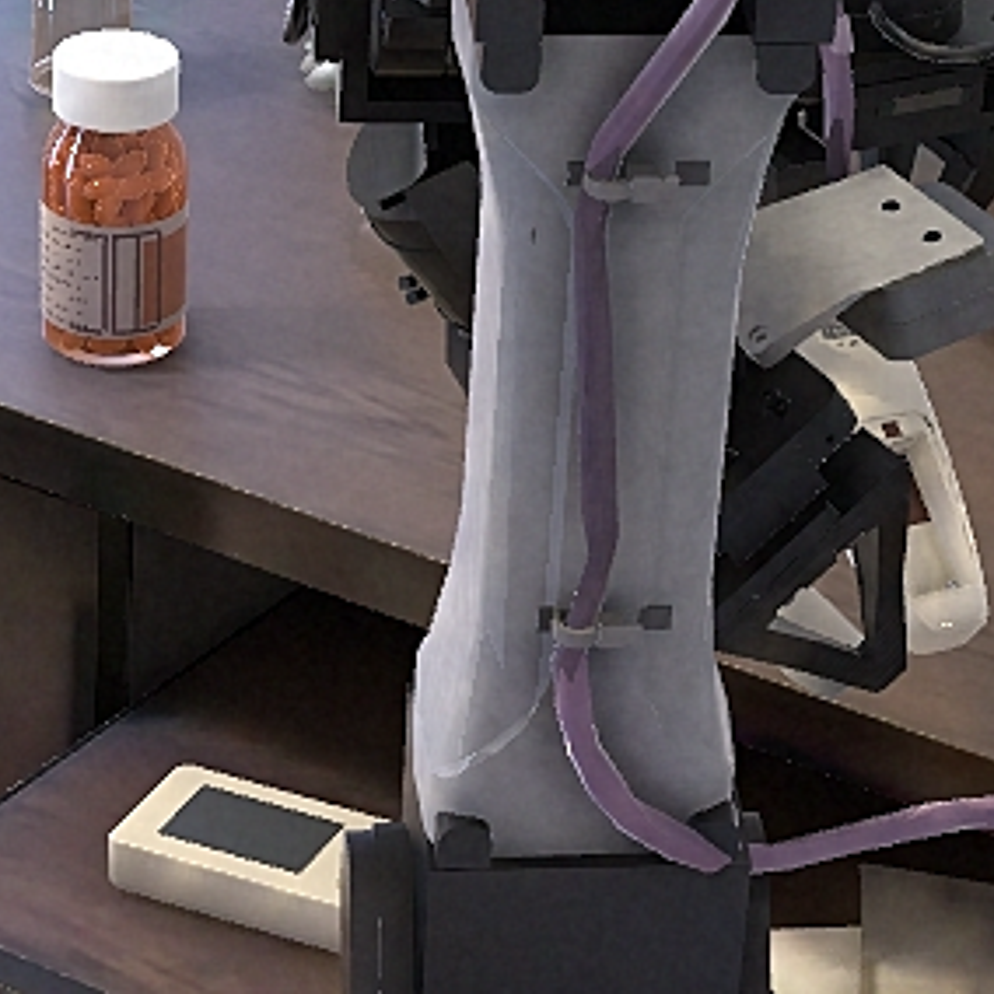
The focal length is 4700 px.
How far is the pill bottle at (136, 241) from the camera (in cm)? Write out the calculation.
Physical size ≈ 4.6 cm
Edges: (42, 241), (188, 241)
Size in the image = 188 − 42 = 146 px
Distance from the camera = focal length × physical size / size in the image = 4700 × 4.6 / 146 = 148.1 cm
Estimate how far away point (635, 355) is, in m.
0.89
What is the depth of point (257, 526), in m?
1.46
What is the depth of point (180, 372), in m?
1.52
